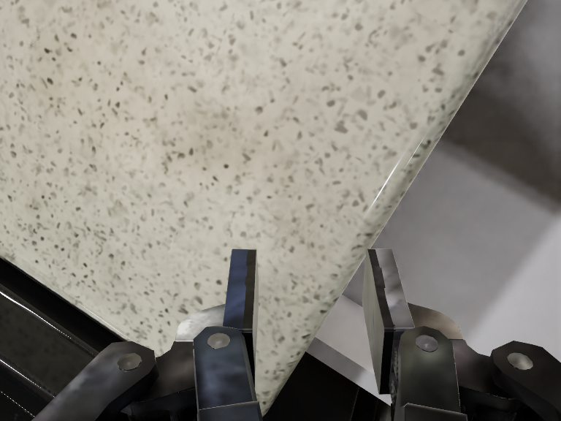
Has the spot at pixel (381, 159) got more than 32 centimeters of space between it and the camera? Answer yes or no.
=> no
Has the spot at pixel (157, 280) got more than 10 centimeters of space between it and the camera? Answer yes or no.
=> yes
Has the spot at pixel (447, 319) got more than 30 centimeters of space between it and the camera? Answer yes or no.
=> no
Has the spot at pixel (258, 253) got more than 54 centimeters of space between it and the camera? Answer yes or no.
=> no
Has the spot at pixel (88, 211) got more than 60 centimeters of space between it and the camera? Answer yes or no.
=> no
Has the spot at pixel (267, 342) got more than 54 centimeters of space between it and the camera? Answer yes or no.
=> no
